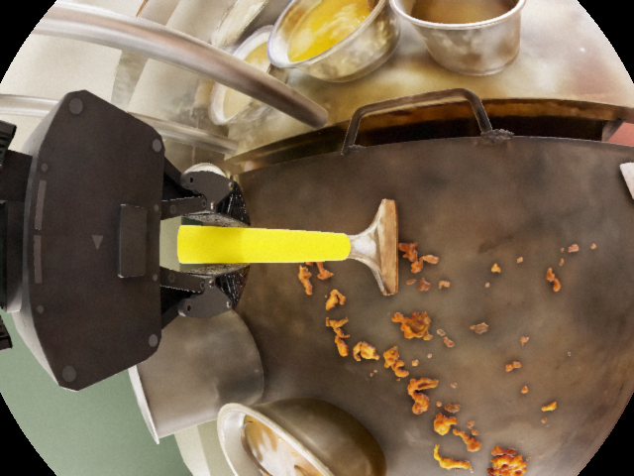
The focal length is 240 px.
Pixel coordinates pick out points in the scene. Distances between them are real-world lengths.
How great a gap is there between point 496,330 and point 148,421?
578 mm

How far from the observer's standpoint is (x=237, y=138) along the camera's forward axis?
51.6 cm

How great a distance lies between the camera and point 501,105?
0.653 feet

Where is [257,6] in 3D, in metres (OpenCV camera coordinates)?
(-0.137, -0.529, 0.364)

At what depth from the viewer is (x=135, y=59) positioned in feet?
0.523

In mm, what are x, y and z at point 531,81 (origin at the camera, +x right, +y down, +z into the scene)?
(247, -179, 158)

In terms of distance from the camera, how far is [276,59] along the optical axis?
0.294 m

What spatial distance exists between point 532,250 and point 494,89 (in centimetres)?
18.6

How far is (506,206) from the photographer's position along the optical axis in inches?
6.98

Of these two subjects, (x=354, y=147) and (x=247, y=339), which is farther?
(x=247, y=339)

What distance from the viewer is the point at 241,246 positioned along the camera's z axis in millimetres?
170

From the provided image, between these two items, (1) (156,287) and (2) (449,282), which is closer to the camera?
(1) (156,287)

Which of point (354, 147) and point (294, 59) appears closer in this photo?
point (354, 147)

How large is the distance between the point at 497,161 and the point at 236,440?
53.5 centimetres

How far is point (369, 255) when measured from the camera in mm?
224

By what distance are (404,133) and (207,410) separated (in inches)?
20.51

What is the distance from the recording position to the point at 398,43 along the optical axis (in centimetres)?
26.2
